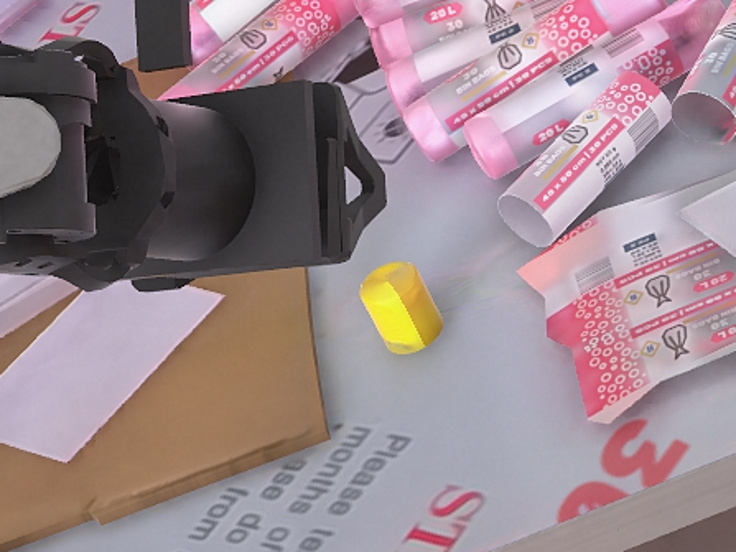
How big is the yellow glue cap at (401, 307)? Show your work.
Actual size ≈ 3.8 cm
Edges: (381, 266), (422, 349)
Size in pixels = sqrt((422 - 381)^2 + (349 - 266)^2) = 93 px
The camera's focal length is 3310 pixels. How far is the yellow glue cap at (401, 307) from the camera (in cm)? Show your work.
Distance from the camera = focal length * actual size / size in pixels = 3310 * 3.8 / 93 = 135.2 cm
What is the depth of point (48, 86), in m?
1.10
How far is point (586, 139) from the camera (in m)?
1.37
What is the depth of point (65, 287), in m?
1.49
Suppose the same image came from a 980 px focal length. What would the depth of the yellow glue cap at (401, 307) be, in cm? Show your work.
Distance from the camera = focal length * actual size / size in pixels = 980 * 3.8 / 93 = 40.0 cm
